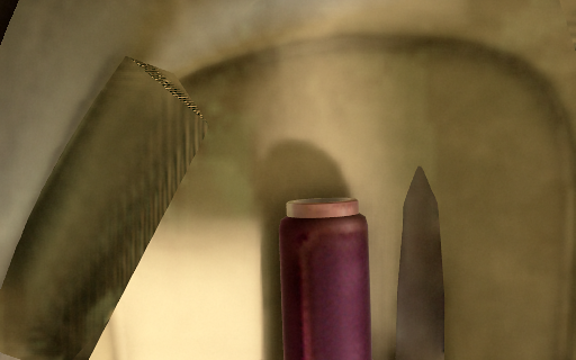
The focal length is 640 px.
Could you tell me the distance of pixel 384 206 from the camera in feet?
0.502

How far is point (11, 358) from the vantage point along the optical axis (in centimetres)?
9.6

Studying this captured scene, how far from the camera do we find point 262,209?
155 mm

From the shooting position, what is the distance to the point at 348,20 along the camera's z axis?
13.6 cm

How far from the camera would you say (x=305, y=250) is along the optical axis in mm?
136

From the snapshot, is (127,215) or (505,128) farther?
(505,128)

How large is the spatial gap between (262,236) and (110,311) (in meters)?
0.079

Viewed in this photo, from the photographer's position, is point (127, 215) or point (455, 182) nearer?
point (127, 215)

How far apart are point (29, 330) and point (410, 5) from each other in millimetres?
86

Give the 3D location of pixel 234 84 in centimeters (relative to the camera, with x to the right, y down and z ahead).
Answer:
(-1.3, -2.3, 15.4)

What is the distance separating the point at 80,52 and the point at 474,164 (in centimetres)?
10.8

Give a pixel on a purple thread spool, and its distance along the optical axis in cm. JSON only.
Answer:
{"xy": [335, 272], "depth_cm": 13.5}

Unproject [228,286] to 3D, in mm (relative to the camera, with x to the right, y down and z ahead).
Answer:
(-14, 26, 157)

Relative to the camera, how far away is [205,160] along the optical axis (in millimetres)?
156

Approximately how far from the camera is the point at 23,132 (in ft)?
0.203

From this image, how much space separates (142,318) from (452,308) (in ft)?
0.248

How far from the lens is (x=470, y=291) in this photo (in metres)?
0.152

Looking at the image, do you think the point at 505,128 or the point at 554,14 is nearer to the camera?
the point at 554,14
